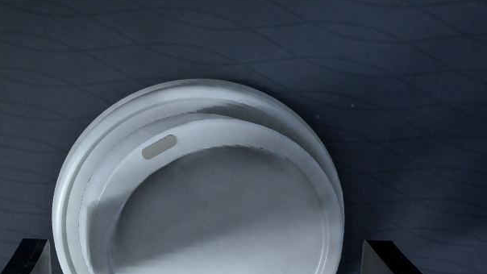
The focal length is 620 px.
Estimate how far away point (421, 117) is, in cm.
18.7
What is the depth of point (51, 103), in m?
0.19
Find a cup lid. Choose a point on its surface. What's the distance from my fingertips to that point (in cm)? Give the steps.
Where the fingertips would meet: at (205, 252), depth ≈ 18.4 cm
Cup lid: at (251, 271), depth ≈ 18.3 cm
Forward = object depth − fingertip depth = 18.3 − 18.4 = -0.1 cm
Right of the fingertips ≈ 1.4 cm
Down from the fingertips ≈ 0.6 cm
Total distance = √(forward² + right² + down²) = √((-0.1)² + 1.4² + 0.6²) = 1.5 cm
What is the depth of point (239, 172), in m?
0.18
